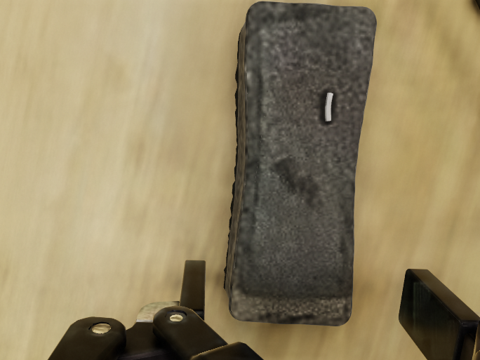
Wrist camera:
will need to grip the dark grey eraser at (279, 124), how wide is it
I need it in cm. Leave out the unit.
5.0
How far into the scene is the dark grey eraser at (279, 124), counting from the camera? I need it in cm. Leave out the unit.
17.4
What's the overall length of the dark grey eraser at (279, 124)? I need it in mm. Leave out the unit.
123
